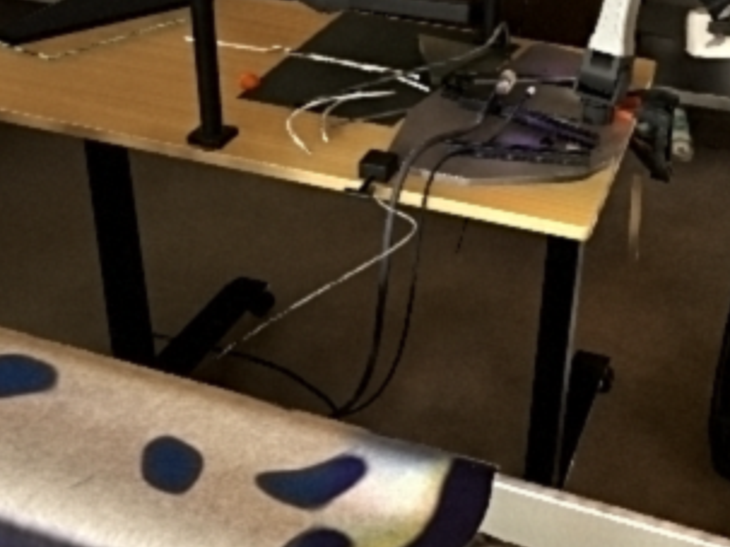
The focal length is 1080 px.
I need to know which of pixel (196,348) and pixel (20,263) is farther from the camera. Pixel (20,263).
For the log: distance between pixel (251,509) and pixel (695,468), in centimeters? 144 cm.
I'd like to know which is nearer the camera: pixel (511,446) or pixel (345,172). Pixel (345,172).
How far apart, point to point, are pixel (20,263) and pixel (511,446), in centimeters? 143 cm.
